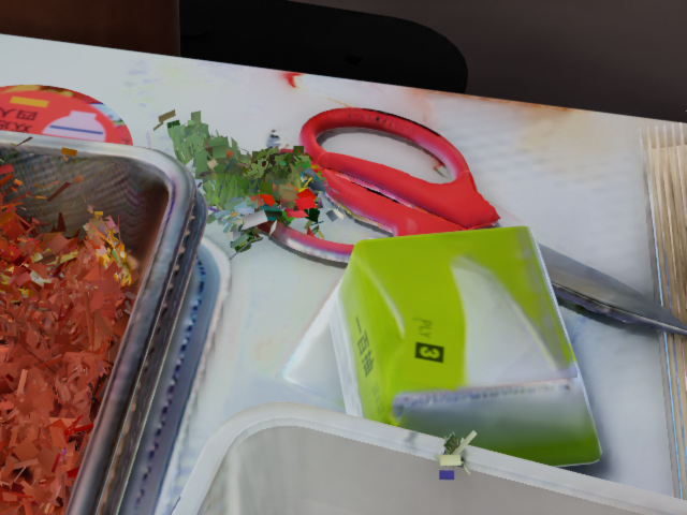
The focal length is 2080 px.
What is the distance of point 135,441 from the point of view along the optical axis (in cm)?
79.1

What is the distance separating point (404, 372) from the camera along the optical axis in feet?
2.621

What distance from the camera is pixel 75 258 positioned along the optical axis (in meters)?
0.914

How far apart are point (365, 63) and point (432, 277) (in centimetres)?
66.4

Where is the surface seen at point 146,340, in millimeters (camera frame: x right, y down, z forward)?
(-77, 33, 816)

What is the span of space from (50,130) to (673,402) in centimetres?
32.8

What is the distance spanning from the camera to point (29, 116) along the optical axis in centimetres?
99.7

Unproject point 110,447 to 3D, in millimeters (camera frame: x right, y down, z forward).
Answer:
(-87, 71, 772)

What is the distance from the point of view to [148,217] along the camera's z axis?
2.978 ft

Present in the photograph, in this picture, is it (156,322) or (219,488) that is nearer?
(219,488)

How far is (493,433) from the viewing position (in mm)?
812

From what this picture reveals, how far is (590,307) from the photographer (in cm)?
89.8

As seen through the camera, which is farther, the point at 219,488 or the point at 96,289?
the point at 96,289

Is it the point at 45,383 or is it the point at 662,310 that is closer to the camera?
the point at 45,383

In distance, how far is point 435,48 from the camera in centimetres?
150.4

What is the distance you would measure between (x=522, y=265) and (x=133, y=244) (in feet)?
0.588

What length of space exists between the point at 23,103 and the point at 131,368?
0.244 m
